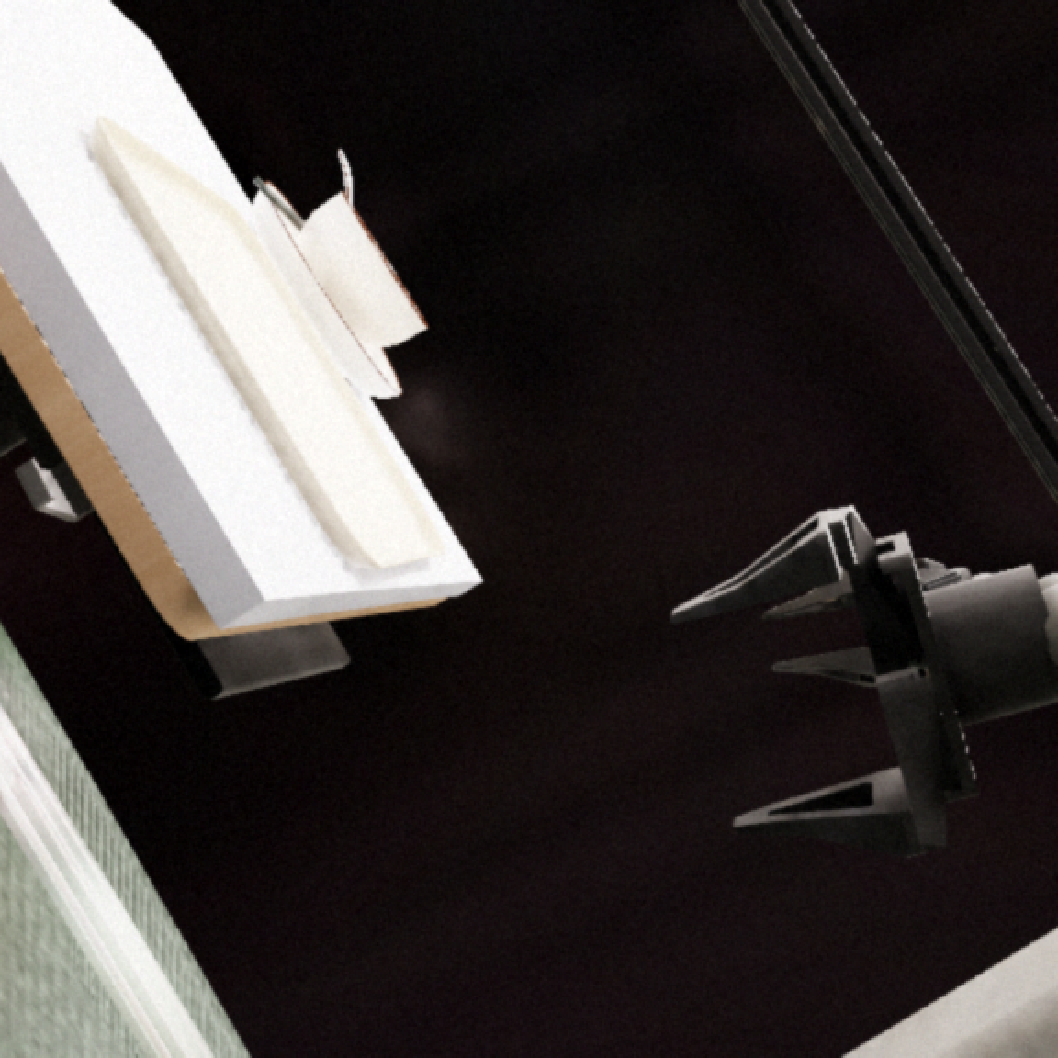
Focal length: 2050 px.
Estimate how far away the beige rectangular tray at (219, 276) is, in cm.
115.4
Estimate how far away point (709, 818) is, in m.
2.316
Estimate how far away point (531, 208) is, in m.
2.343
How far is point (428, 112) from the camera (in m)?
2.324
